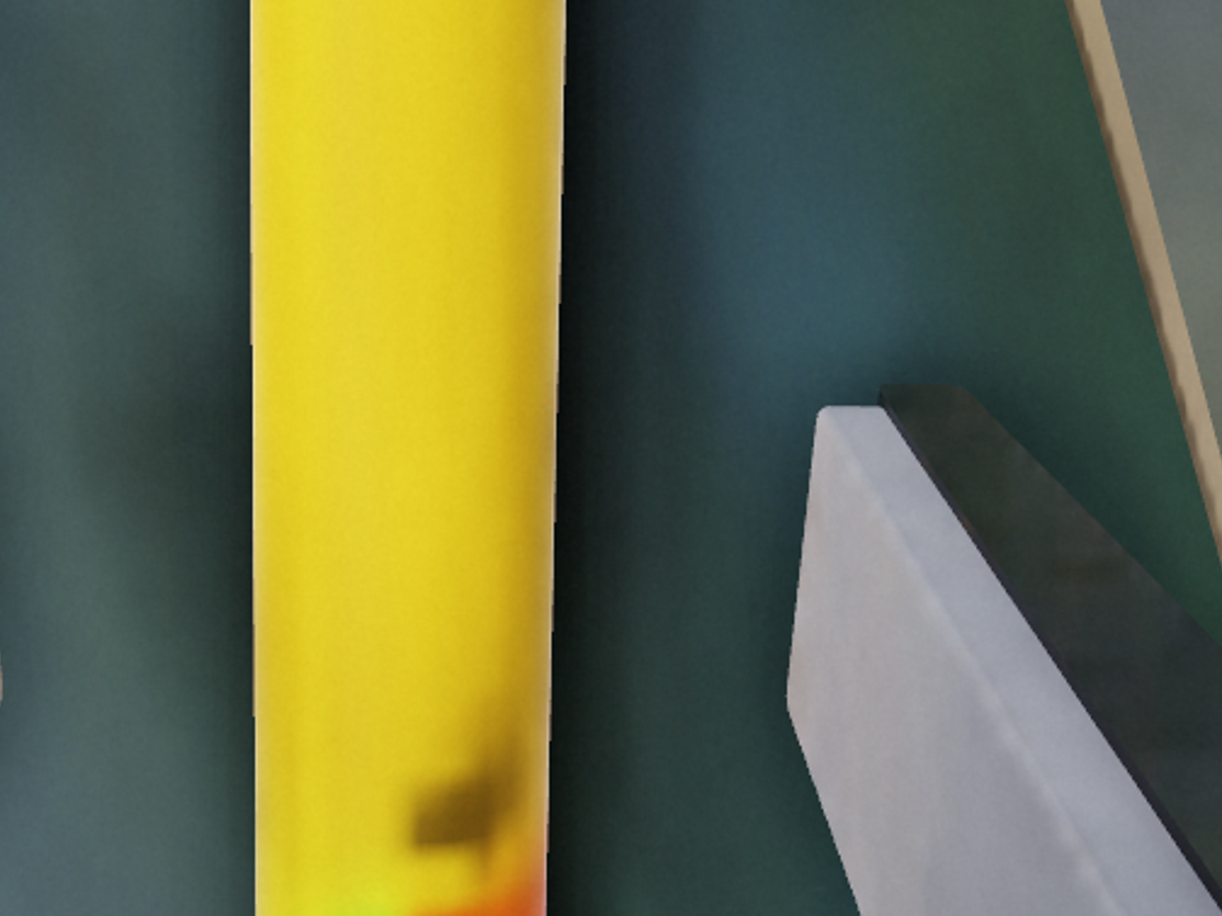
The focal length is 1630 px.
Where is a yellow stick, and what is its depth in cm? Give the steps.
Position in the image: (370, 742)
Edges: (253, 510), (553, 510)
Span in pixels = 553 - 253 = 300 px
Real span: about 1.7 cm
Depth = focal length * real span / span in pixels = 1630 * 1.7 / 300 = 9.2 cm
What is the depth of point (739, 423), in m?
0.102
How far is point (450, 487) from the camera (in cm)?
8.5
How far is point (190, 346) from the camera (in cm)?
10.0
